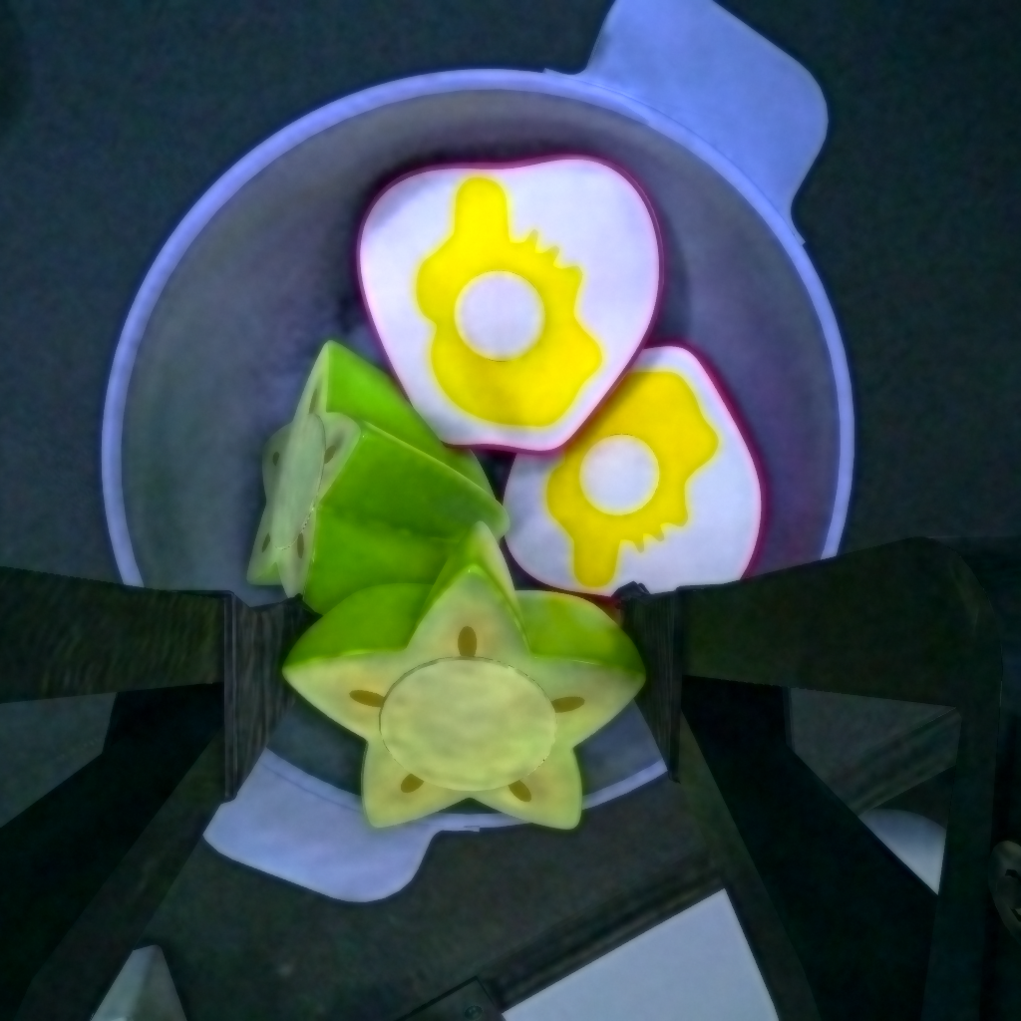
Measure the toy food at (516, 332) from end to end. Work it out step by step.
Real size ≈ 5.2 cm
Endpoints: (501, 161), (527, 454)
Apparent size = √((527 − 501)² + (454 − 161)²) = 294 px
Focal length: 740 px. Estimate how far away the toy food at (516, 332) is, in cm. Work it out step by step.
Depth = focal length × real size / apparent size = 740 × 5.2 / 294 = 13.1 cm
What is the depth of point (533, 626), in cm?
10.7
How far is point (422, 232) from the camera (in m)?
0.128
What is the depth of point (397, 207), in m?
0.127
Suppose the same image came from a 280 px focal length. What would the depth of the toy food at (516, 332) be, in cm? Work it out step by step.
Depth = focal length × real size / apparent size = 280 × 5.2 / 294 = 5.0 cm
